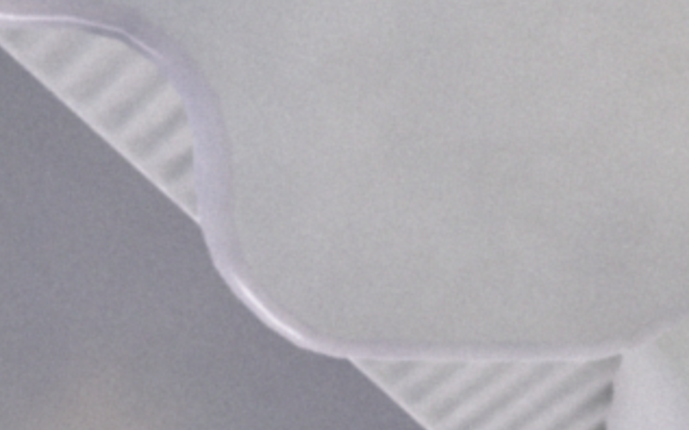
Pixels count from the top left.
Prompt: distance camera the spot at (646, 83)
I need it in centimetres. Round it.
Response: 9 cm

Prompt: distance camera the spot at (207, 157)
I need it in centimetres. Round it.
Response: 9 cm

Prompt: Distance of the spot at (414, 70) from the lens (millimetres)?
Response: 84 mm

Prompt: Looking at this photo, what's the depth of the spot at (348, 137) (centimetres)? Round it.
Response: 9 cm

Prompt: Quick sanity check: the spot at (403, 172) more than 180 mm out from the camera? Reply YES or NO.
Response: NO

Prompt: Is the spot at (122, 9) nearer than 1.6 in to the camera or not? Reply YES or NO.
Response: NO

